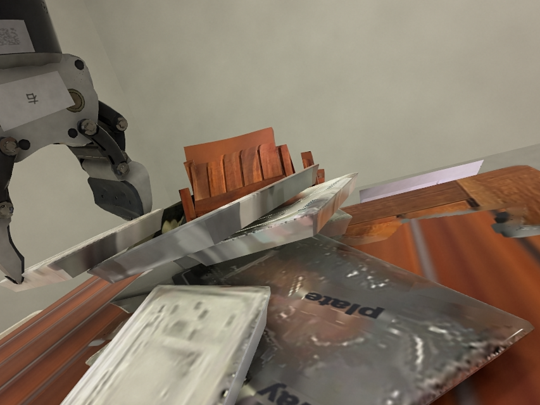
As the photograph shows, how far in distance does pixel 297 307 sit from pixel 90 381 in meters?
0.082

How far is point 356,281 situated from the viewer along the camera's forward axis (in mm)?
137

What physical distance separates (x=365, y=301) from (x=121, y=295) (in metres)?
0.147

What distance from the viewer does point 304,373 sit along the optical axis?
0.100 meters

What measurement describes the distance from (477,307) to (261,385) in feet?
0.245

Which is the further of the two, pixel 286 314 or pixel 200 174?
pixel 200 174

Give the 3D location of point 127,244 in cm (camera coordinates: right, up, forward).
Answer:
(-7.9, -2.3, 17.6)

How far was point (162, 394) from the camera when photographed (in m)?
0.096

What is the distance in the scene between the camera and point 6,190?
0.160m

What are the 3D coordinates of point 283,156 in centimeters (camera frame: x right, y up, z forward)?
(3.2, 11.0, 77.3)

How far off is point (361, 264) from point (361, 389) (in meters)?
0.062

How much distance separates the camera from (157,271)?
23.6 cm

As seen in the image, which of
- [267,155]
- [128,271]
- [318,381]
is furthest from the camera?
[267,155]

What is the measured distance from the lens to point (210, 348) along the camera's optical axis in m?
0.103

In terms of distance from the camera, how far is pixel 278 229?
0.485 feet

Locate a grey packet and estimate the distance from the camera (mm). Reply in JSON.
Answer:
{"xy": [182, 240], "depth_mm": 125}

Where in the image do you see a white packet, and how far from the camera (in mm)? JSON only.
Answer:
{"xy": [83, 260], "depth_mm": 154}

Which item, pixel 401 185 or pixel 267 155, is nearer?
pixel 267 155

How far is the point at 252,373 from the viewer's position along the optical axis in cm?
10.4
